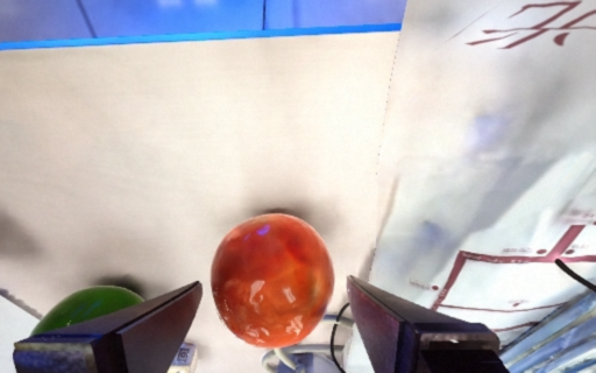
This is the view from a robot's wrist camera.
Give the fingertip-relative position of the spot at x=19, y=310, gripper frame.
left: 27 centimetres; down: 9 centimetres; forward: 8 centimetres
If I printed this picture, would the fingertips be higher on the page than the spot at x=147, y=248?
no
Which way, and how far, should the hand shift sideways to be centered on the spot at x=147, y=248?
left: 11 centimetres
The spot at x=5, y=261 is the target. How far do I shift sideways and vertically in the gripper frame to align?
left: 24 centimetres; down: 2 centimetres
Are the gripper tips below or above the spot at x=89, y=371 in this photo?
above
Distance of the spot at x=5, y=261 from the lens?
22 centimetres
